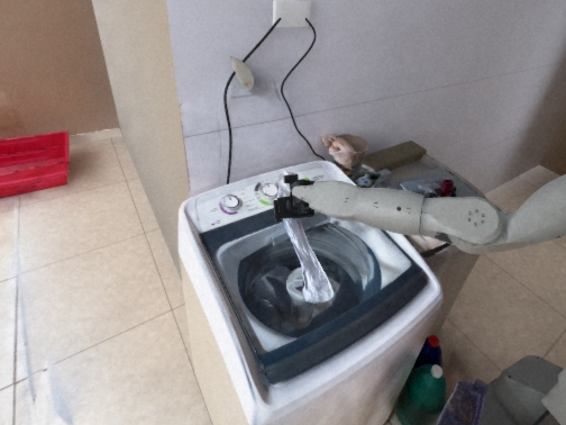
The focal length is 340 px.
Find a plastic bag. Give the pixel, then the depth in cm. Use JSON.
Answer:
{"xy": [320, 288], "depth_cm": 96.4}

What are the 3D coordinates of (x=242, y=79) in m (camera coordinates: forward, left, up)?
(0.996, 0.121, 0.416)

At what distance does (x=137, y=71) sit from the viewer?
1493 millimetres

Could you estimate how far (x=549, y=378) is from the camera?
4.299 feet

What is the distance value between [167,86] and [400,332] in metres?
0.979

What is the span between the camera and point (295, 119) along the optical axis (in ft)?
4.080

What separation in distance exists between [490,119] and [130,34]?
2.150 metres

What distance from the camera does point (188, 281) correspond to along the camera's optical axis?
1.158 m

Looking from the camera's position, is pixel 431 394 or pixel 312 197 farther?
pixel 431 394

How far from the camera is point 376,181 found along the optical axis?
4.608 ft

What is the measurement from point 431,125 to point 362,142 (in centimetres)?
64.2

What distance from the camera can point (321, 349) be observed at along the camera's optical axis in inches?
34.99

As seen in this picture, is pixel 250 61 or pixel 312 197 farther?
pixel 250 61

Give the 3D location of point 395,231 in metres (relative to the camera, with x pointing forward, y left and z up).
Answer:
(0.796, -0.272, -0.034)

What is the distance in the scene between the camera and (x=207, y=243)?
106.5cm

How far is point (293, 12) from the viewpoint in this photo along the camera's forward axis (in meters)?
0.951

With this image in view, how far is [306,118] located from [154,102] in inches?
23.44

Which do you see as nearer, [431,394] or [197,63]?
[197,63]
